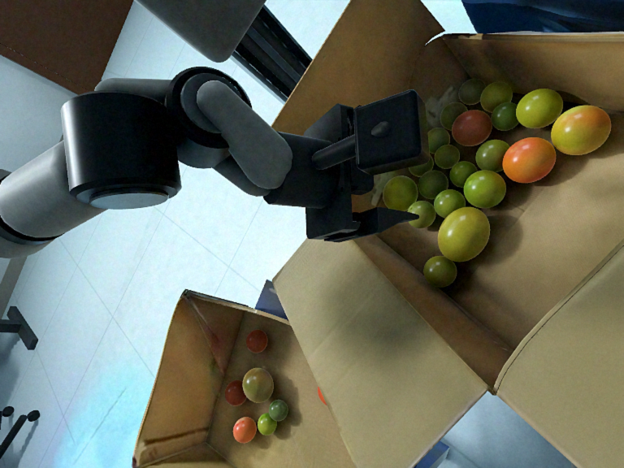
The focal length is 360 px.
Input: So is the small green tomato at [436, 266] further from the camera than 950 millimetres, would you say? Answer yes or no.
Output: no
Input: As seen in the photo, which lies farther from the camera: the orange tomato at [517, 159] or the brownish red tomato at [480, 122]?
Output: The brownish red tomato is further.
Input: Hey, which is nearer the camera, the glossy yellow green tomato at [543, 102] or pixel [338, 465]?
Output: The glossy yellow green tomato at [543, 102].
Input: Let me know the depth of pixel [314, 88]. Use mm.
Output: Roughly 427 millimetres from the viewpoint.
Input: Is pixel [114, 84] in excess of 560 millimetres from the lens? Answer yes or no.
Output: no
